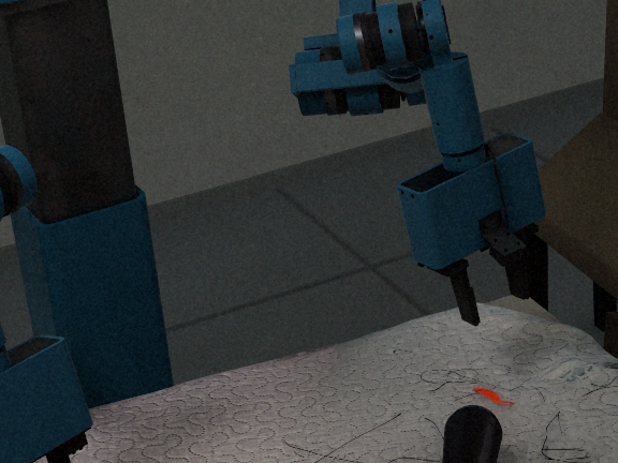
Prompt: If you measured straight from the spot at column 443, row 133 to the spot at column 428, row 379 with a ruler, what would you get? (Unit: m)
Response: 0.30 meters

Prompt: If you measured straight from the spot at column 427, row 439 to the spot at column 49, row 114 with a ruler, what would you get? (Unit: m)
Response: 0.61 meters

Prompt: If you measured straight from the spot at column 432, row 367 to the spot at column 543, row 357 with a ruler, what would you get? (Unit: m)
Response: 0.12 meters

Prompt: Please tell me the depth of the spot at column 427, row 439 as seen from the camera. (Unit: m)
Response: 1.65 meters

